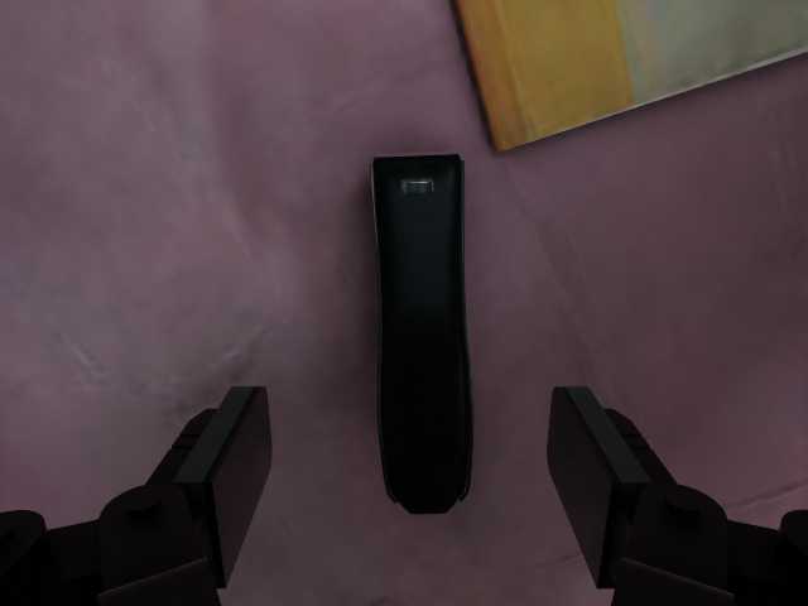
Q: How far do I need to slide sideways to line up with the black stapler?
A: 0.3 cm to the right
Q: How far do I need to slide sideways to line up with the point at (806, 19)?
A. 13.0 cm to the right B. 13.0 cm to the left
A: A
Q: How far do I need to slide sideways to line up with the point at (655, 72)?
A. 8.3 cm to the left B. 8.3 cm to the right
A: B
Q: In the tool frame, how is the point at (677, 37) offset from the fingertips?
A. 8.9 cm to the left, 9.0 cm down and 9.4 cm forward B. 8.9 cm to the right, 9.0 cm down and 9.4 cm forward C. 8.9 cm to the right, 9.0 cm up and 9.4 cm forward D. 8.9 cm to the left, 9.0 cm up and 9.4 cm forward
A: C
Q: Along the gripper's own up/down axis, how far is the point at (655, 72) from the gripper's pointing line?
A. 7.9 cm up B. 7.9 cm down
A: A
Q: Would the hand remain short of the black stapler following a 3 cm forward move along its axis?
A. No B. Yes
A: B
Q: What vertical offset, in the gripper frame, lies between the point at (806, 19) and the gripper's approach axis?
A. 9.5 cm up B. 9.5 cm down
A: A
